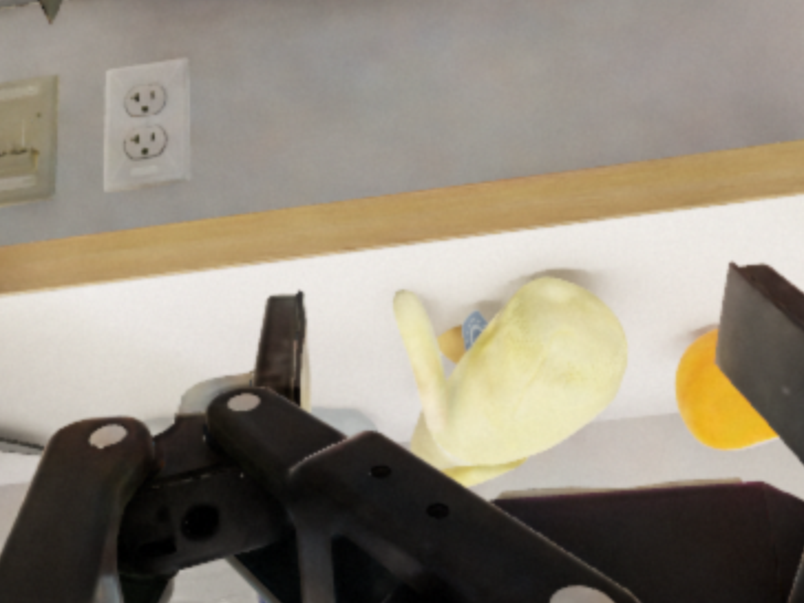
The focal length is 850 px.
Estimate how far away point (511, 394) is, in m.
0.280
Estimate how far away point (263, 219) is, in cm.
26.3
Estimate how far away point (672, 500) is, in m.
0.098
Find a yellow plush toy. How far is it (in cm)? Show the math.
Position in the image: (559, 356)
Opposite edges: (417, 389), (624, 373)
Span in the image = √((624 - 417)² + (389 - 373)²) = 208 px
True span ≈ 7.0 cm
Distance from the camera = focal length × true span / span in the image = 850 × 7.0 / 208 = 28.6 cm
